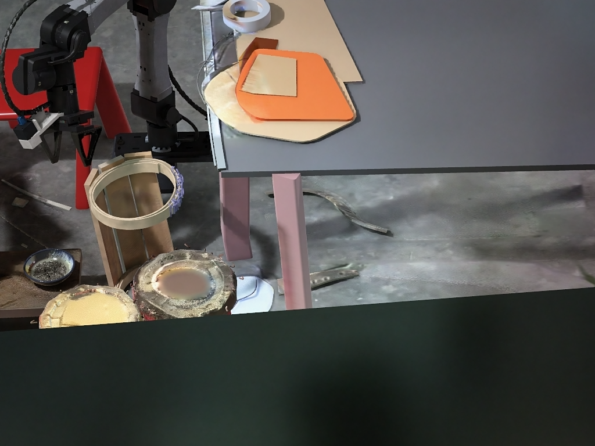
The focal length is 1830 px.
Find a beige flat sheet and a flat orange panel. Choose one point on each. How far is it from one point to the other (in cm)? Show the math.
Beige flat sheet: at (259, 81), depth: about 319.7 cm
Flat orange panel: at (310, 83), depth: about 319.2 cm
Gap in the image plane: about 8.9 cm
Depth gap = 319.7 - 319.2 = 0.5 cm
Distance = sqrt(gap in the image plane^2 + depth gap^2) = sqrt(8.9^2 + 0.5^2) = 8.9 cm
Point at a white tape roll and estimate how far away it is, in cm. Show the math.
Position in the image: (230, 20)
Edge pixels: (223, 16), (270, 16)
Span in pixels = 270 - 223 = 47 px
Real span: about 8.7 cm
Distance = focal length * real span / span in pixels = 1830 * 8.7 / 47 = 338.7 cm
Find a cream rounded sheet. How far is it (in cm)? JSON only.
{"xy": [221, 103], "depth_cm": 316.3}
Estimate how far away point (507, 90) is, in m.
3.182
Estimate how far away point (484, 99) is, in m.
3.163
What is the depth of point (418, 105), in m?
3.154
